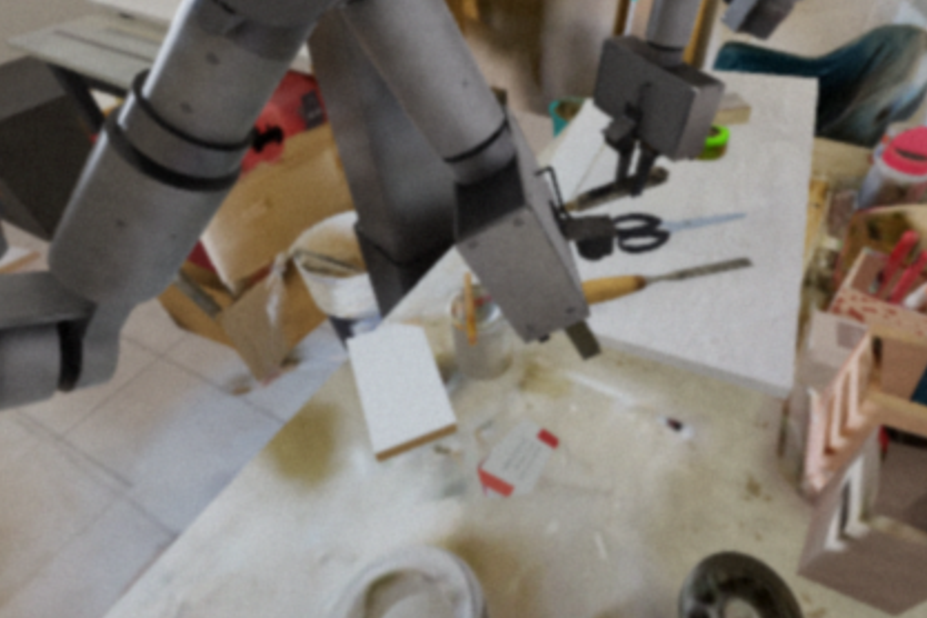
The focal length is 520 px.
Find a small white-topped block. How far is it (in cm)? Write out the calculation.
Position in the image: (383, 356)
Opposite edges: (360, 401), (440, 374)
Size in pixels = √((440 - 360)² + (401 - 374)²) = 84 px
True size ≈ 8.7 cm
Distance from the camera = focal length × true size / size in pixels = 520 × 8.7 / 84 = 53.9 cm
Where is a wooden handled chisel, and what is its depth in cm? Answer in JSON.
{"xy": [614, 287], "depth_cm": 59.5}
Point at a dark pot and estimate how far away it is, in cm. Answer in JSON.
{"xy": [732, 596], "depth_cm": 38.7}
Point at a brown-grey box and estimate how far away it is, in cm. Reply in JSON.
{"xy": [859, 545], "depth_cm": 38.4}
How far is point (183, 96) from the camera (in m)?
0.223
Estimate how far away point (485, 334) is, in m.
0.533
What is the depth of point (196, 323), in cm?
158.1
